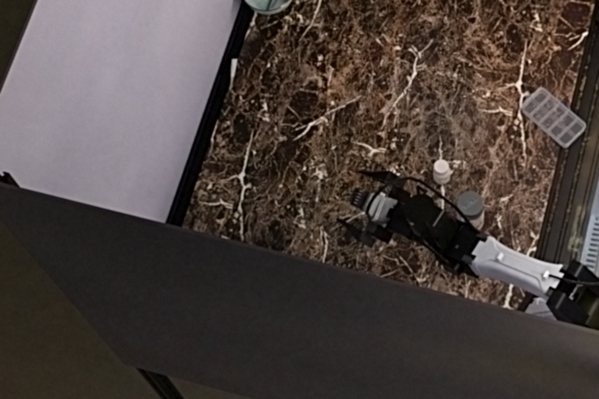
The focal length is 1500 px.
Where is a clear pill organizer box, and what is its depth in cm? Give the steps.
Pixel: (544, 105)
Edges: (541, 128), (562, 103)
Span in pixels = √((562 - 541)² + (128 - 103)²) = 33 px
Real span ≈ 6.8 cm
Depth = focal length × real span / span in pixels = 1500 × 6.8 / 33 = 309.1 cm
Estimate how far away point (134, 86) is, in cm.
270.1
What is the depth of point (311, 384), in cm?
269.7
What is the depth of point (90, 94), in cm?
248.9
